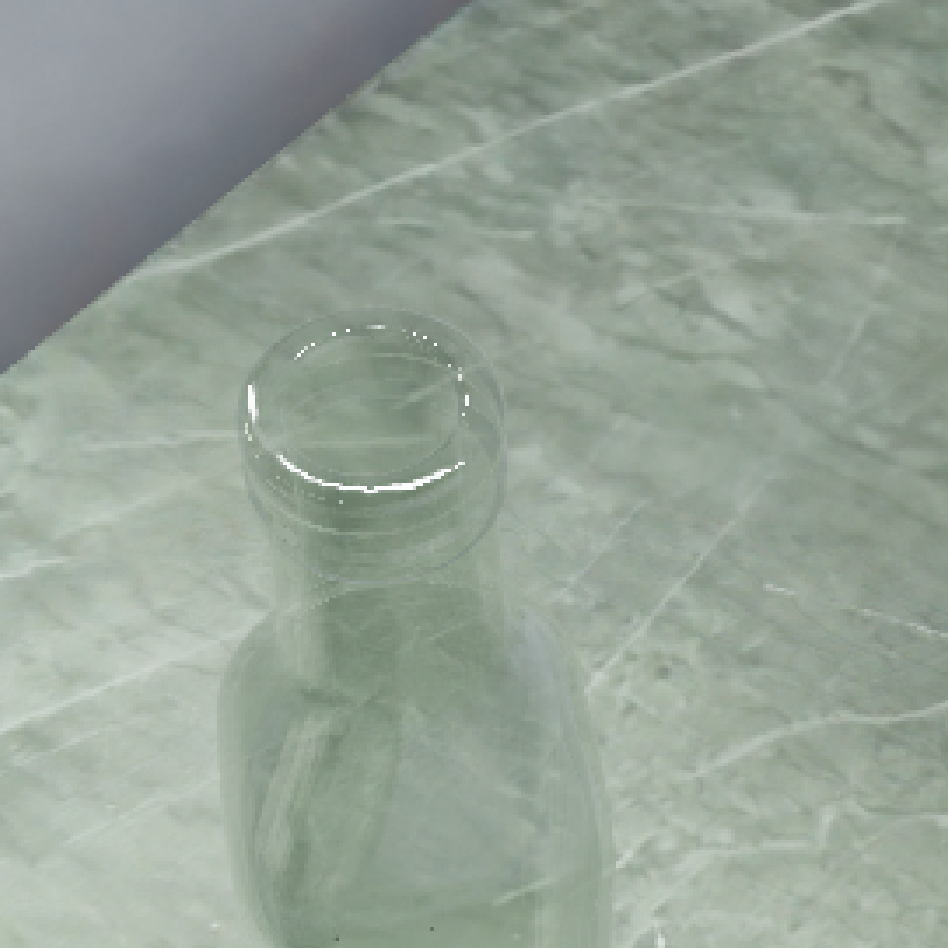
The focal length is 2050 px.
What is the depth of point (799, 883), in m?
0.481
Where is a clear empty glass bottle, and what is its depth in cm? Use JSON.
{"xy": [379, 446], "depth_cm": 24.8}
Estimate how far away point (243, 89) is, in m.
0.644
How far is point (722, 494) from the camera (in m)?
0.541
